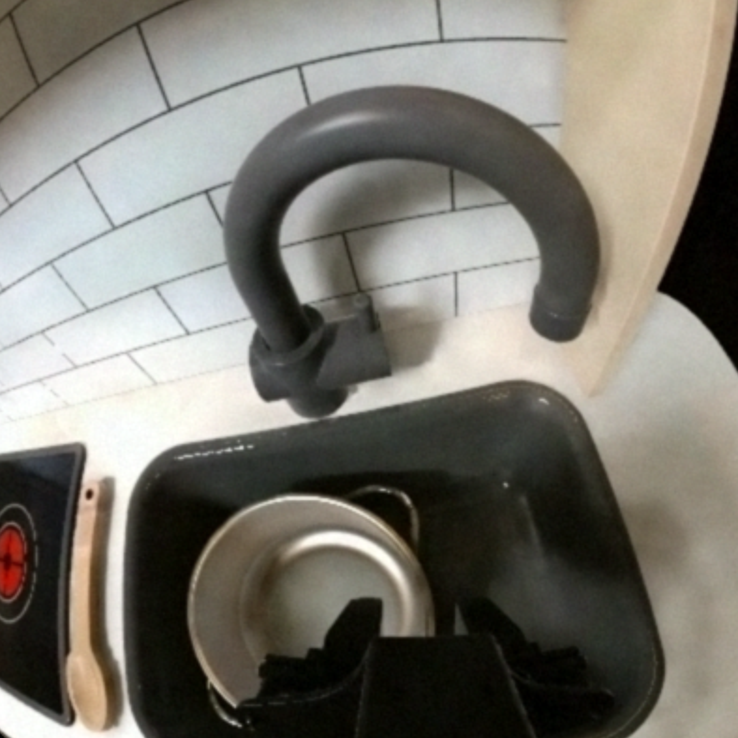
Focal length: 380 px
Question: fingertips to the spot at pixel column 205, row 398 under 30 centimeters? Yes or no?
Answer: yes

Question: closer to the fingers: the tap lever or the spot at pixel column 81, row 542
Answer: It's the tap lever.

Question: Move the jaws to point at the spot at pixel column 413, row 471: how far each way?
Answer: 0.1 centimeters left and 4.6 centimeters up should do it.

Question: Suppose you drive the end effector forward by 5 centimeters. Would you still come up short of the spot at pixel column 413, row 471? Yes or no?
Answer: yes

